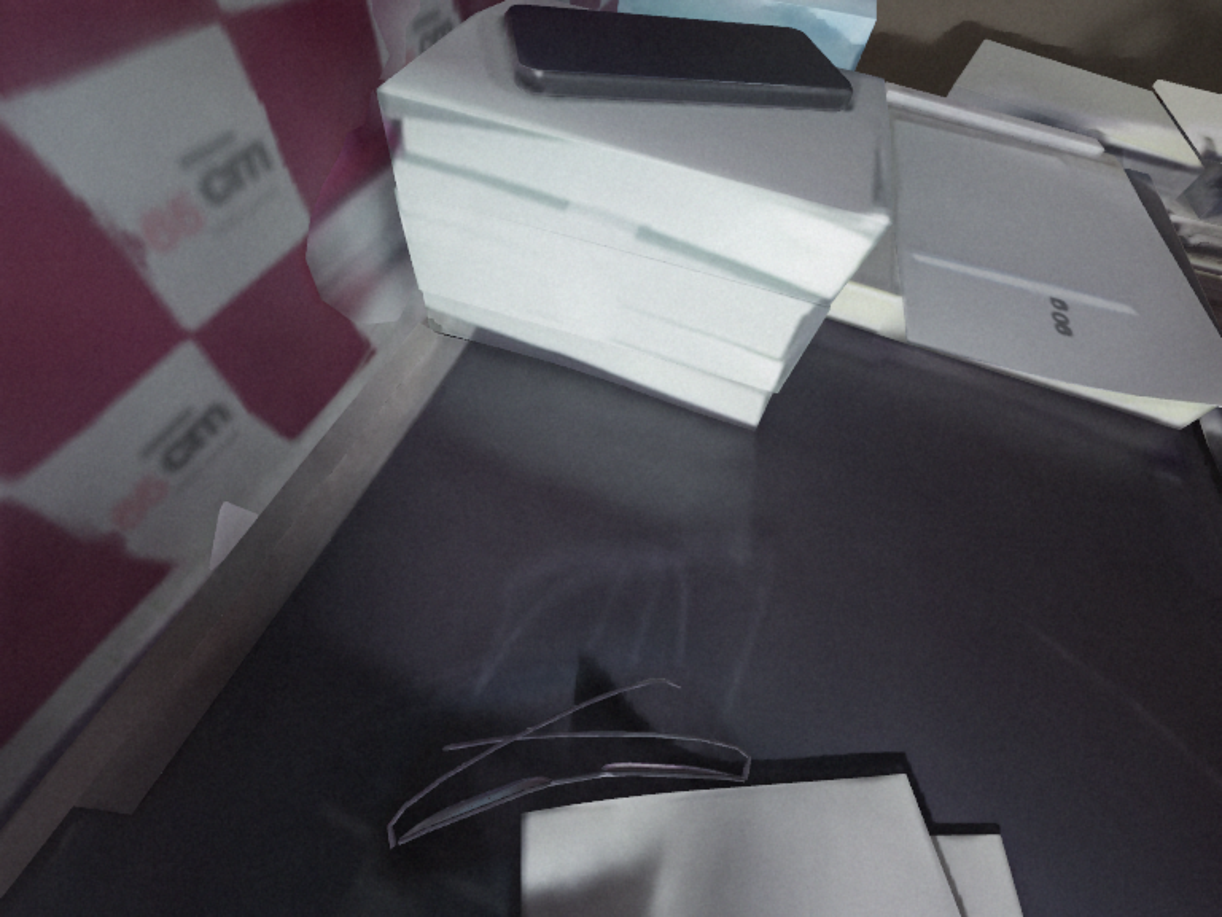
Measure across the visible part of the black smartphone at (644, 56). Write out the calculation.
Physical span: about 15.5 cm
Edge pixels: (509, 49), (836, 67)
Apparent span = sqrt((836 - 509)^2 + (67 - 49)^2) = 327 px
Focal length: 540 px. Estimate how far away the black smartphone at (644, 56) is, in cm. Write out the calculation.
Distance = focal length * physical span / apparent span = 540 * 15.5 / 327 = 25.6 cm
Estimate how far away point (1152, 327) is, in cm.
34.0
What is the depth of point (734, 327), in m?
0.26
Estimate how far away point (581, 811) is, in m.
0.17
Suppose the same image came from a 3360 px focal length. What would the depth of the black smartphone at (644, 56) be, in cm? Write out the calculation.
Distance = focal length * physical span / apparent span = 3360 * 15.5 / 327 = 159.3 cm
